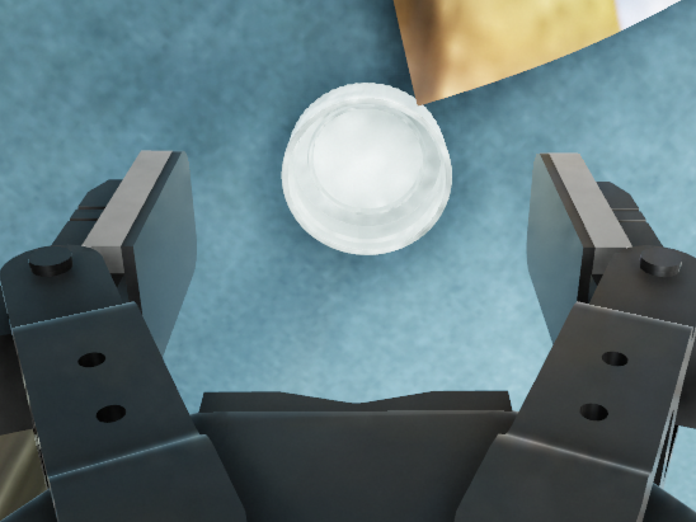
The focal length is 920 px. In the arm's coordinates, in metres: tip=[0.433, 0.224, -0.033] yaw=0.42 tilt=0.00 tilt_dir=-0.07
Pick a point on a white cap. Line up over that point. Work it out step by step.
White cap: pixel (357, 169)
Spot straight below the gripper: (363, 137)
Gap right in the picture ≈ -0.002 m
Gap up in the picture ≈ -0.007 m
Picture right, in the arm's axes = (cos(yaw), sin(yaw)) = (cos(0.42), sin(0.42)) = (0.913, 0.408)
Picture up, in the arm's axes = (-sin(yaw), cos(yaw)) = (-0.408, 0.913)
Move = gap right · picture right + gap up · picture up = -0.002 · (0.913, 0.408) + (-0.007) · (-0.408, 0.913) = (0.001, -0.007) m
Goal = tip + move = (0.433, 0.224) + (0.001, -0.007) = (0.434, 0.217) m
Length of the move = √(0.001² + (-0.007)²) = 0.007 m
Lined up before moving (within 0.02 m)? 0.007 < 0.02, so yes
